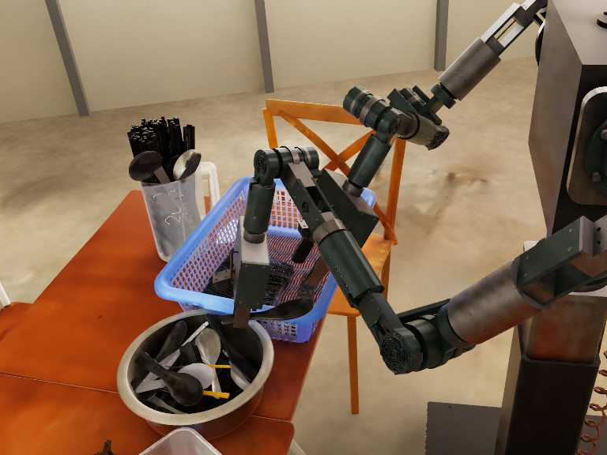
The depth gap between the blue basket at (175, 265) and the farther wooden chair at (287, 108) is 69.2 cm.
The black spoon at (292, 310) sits 109.5 cm from the camera.
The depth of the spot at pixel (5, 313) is 191.3 cm.
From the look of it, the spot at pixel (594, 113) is 73.0 cm from the camera.
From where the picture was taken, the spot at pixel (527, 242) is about 116.0 cm away.
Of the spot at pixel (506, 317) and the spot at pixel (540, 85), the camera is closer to the spot at pixel (506, 317).
